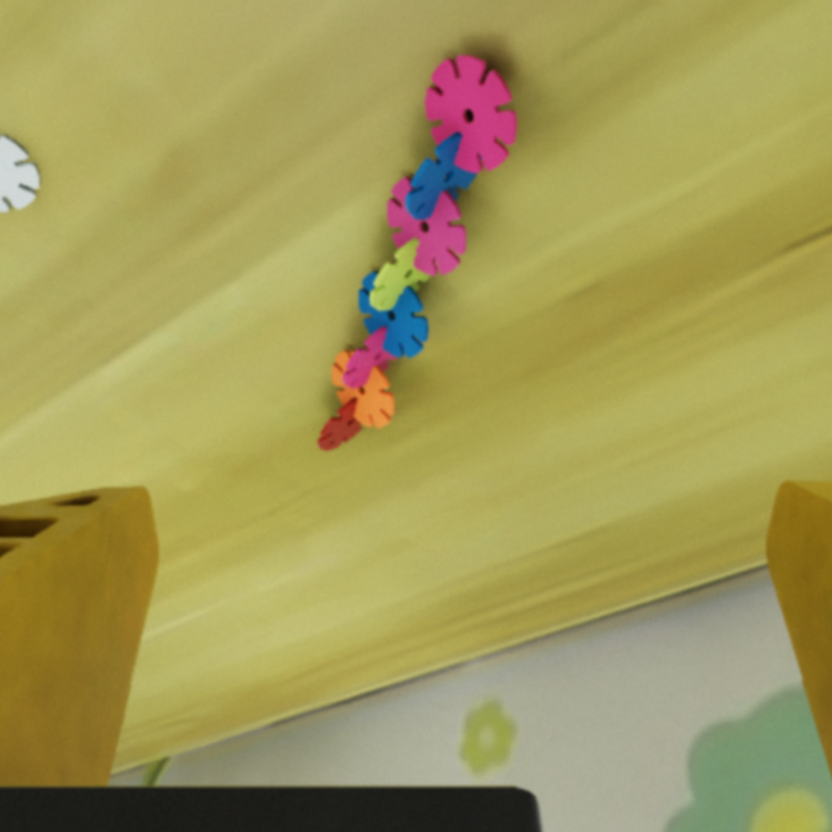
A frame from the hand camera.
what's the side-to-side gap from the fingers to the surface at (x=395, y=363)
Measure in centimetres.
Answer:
1.6 centimeters to the left
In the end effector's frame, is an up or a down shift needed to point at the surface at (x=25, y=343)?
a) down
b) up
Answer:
a) down
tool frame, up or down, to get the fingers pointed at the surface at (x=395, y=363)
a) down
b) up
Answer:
a) down
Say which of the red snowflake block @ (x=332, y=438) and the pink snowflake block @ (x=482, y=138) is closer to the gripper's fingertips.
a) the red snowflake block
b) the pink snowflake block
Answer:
b) the pink snowflake block
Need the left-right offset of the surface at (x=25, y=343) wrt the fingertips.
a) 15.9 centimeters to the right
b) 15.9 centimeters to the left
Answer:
b) 15.9 centimeters to the left
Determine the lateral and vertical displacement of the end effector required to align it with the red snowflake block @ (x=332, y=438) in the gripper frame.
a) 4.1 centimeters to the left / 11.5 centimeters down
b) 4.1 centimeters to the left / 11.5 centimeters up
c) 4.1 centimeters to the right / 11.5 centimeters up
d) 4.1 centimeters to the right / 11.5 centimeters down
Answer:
a) 4.1 centimeters to the left / 11.5 centimeters down
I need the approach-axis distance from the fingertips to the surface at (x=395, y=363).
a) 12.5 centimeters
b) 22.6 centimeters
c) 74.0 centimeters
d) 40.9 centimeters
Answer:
b) 22.6 centimeters
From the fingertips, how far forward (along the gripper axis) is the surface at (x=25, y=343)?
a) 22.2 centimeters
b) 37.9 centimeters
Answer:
a) 22.2 centimeters
